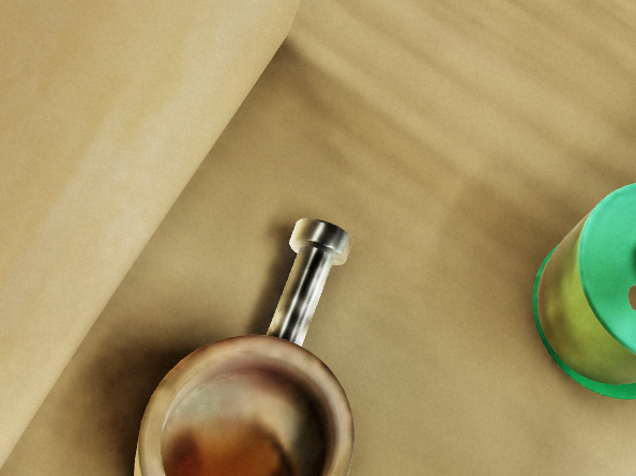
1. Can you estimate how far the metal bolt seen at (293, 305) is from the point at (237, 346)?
Roughly 29 mm.
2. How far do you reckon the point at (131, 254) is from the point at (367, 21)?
Somewhere around 108 mm.
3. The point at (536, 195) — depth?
Estimated at 371 mm.
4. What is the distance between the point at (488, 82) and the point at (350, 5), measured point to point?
Just about 46 mm.
